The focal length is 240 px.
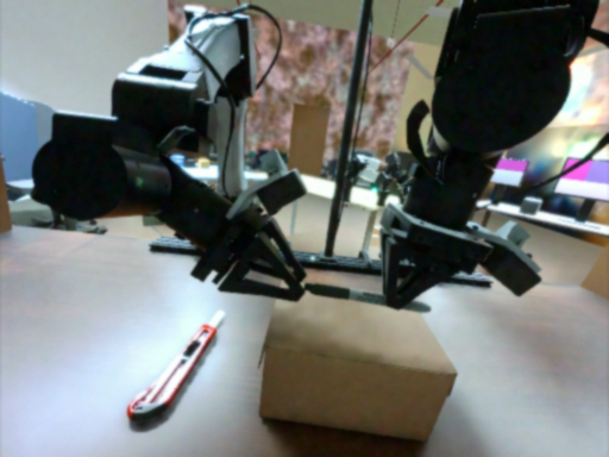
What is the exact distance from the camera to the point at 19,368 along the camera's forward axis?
292mm

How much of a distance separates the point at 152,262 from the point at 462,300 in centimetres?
72.9

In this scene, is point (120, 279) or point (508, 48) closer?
point (508, 48)

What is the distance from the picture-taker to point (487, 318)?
520 millimetres

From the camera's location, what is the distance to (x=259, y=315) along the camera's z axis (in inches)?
17.13

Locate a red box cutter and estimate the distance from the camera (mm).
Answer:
(158,398), 275 mm

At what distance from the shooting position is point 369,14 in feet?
1.632

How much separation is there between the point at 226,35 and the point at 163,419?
475 mm

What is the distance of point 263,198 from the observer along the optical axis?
0.715ft

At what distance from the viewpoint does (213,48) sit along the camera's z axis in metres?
0.298

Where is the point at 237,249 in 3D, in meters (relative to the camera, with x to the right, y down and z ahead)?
(-0.062, 0.019, 0.223)

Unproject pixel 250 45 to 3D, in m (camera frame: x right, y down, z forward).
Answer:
(-0.086, -0.289, 0.386)

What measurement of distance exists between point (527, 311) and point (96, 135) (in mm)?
814

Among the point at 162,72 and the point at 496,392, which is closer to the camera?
the point at 162,72

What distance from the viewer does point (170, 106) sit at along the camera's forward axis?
21.8cm

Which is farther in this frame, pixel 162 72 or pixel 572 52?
pixel 162 72

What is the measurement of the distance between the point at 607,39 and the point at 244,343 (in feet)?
1.575

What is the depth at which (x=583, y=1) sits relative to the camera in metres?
0.159
